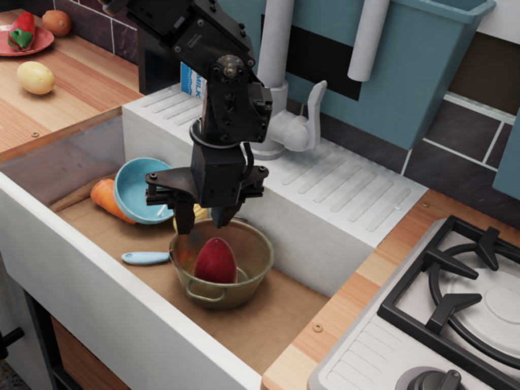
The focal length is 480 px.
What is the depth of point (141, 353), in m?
0.388
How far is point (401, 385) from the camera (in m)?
0.286
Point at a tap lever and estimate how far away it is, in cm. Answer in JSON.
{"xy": [299, 139], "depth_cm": 44.8}
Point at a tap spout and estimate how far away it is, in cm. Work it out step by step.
Position in the image: (267, 61)
Edge pixels: (261, 41), (288, 44)
Apparent span = √((288 - 261)² + (44 - 41)²) = 27 px
Physical span ≈ 2.4 cm
Depth = focal length · physical span / apparent span = 480 · 2.4 / 27 = 42.7 cm
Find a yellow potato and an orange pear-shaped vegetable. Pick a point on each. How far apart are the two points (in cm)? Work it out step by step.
Yellow potato: pixel (34, 74), depth ≈ 51.2 cm
Orange pear-shaped vegetable: pixel (56, 24), depth ≈ 64.4 cm
Gap across the image ≈ 10.5 cm
Depth gap = 64.4 - 51.2 = 13.2 cm
Total distance = √(gap across the image² + depth gap²) = √(10.5² + 13.2²) = 16.9 cm
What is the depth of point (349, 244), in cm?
41.5
